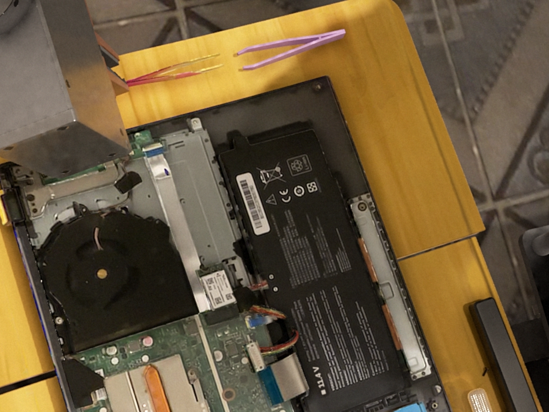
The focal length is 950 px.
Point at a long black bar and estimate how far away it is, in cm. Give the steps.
Pixel: (513, 384)
Endpoints: (489, 363), (516, 353)
Apparent span = sqrt((516 - 489)^2 + (363 - 353)^2) = 29 px
Physical span: about 1.9 cm
Depth = focal length * physical span / apparent span = 950 * 1.9 / 29 = 62.2 cm
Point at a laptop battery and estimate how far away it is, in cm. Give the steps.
Pixel: (279, 233)
Endpoints: (266, 140), (356, 405)
Apparent span = sqrt((356 - 266)^2 + (405 - 140)^2) = 280 px
Physical span: about 17.7 cm
Depth = focal length * physical span / apparent span = 950 * 17.7 / 280 = 60.1 cm
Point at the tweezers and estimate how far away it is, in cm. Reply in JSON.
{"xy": [148, 78], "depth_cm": 61.5}
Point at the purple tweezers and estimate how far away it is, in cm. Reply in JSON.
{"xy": [309, 40], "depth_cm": 65.0}
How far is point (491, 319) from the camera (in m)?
0.624
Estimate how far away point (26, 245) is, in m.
0.562
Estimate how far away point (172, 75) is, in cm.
61.8
